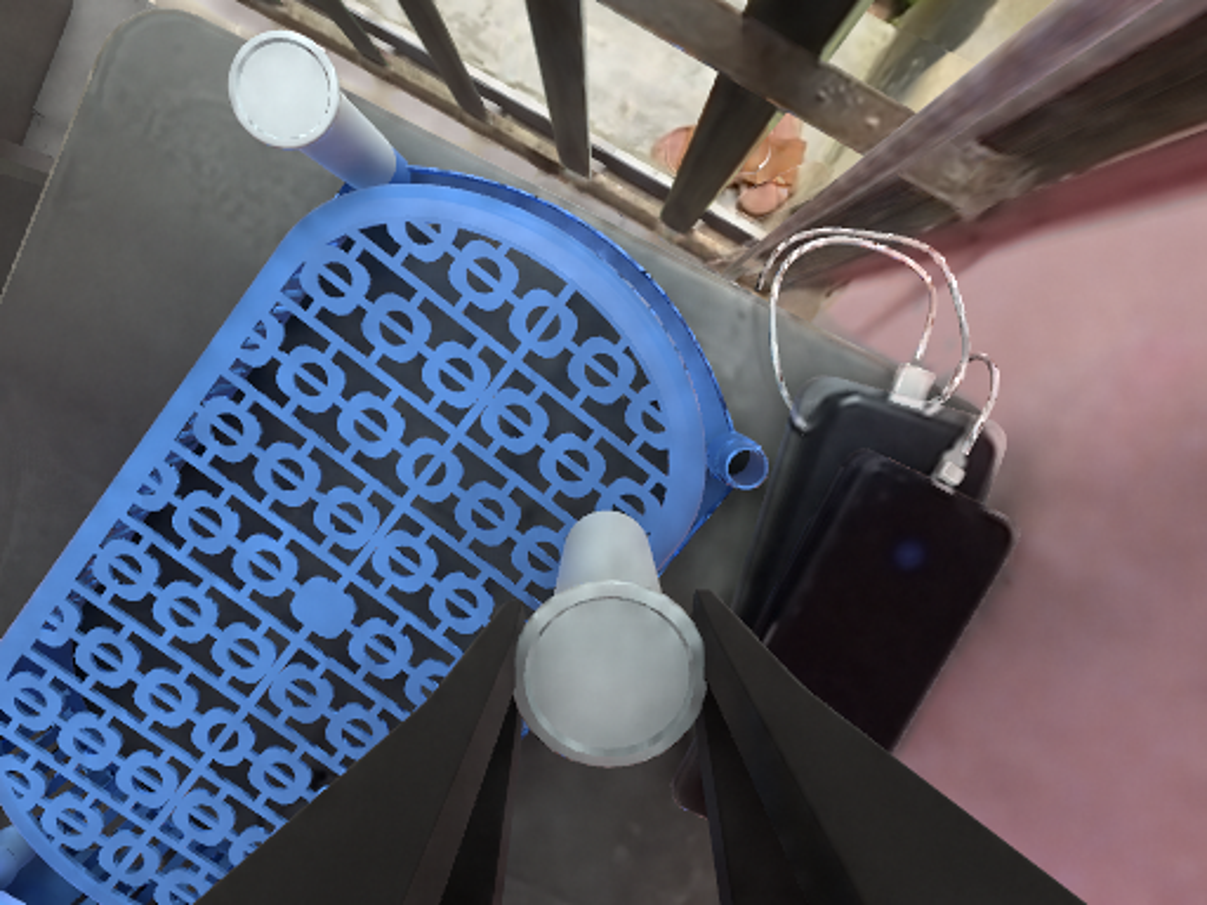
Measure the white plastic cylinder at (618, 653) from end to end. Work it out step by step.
True size ~ 3.7 cm
Endpoints: (568, 758), (657, 575)
Size in the image = sqrt((657 - 568)**2 + (758 - 575)**2) = 203 px
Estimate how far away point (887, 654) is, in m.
0.271
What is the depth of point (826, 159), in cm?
100.2
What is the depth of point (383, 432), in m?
0.220
